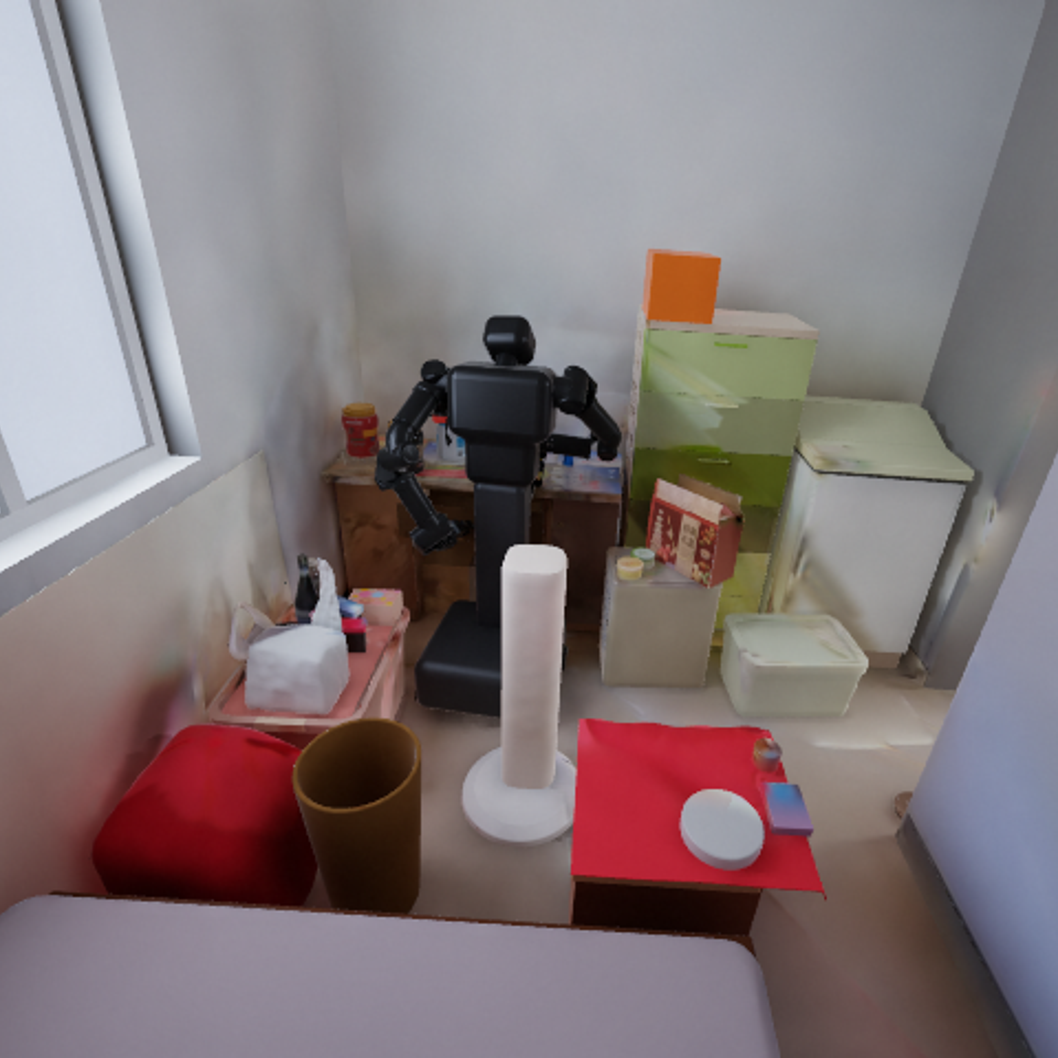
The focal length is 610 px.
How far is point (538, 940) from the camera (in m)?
1.059
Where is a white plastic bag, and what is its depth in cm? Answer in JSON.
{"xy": [305, 677], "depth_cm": 166.5}
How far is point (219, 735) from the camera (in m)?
1.482
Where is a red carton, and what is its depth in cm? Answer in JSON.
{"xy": [682, 505], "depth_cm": 220.0}
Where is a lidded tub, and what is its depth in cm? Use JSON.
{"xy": [792, 662], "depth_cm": 219.9}
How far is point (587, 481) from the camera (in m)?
2.475
